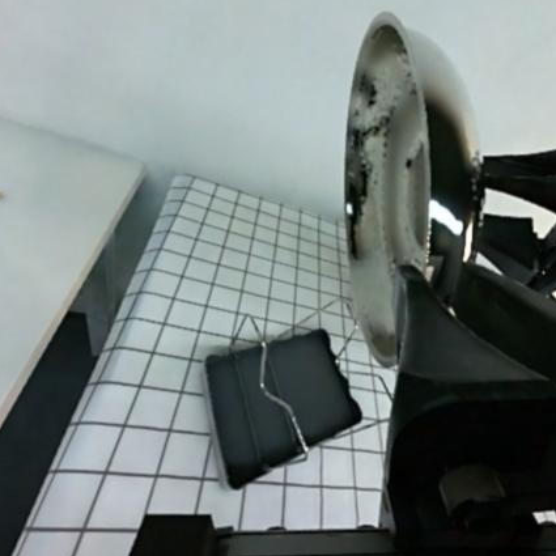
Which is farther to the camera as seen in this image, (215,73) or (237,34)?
(215,73)

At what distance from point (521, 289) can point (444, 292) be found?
0.122 feet

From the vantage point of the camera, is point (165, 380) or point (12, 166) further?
point (12, 166)

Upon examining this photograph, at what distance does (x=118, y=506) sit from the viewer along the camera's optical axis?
1.149ft

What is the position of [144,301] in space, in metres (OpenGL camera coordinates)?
(-0.180, -0.022, -0.452)

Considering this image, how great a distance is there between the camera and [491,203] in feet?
2.04

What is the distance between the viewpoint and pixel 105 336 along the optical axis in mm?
980

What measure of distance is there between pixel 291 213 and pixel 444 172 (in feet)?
1.85

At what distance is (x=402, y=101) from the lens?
19.9cm

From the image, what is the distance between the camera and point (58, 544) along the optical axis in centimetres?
32.8

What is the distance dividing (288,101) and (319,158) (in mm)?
129

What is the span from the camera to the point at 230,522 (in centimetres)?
37.0

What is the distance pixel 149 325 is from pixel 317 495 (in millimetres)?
294

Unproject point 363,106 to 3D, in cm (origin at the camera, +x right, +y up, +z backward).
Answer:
(7.5, 15.3, -23.2)

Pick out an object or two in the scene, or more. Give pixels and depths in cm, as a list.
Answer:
- black rack (297, 387): 46.0 cm

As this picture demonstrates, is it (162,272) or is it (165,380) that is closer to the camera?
(165,380)

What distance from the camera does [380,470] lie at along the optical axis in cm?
44.3

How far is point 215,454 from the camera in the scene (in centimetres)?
38.6
